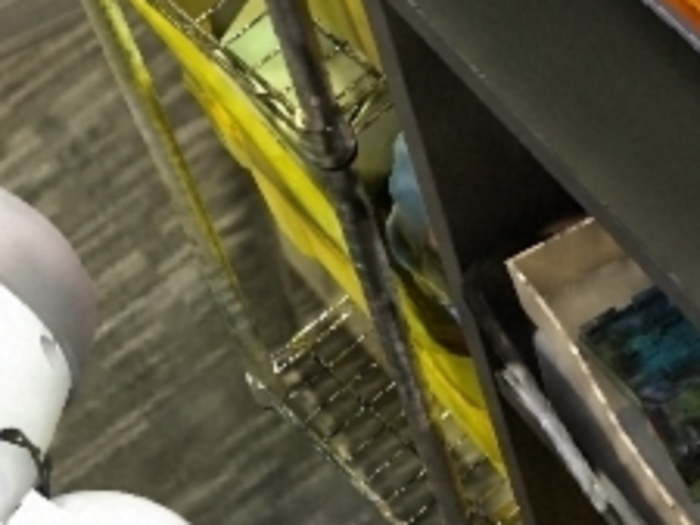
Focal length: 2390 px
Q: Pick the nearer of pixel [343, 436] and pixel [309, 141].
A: pixel [309, 141]
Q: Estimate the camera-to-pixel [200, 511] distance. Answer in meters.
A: about 2.32 m
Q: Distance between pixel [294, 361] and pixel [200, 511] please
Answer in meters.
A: about 0.17 m
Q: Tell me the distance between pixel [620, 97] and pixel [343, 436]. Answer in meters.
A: about 1.26 m
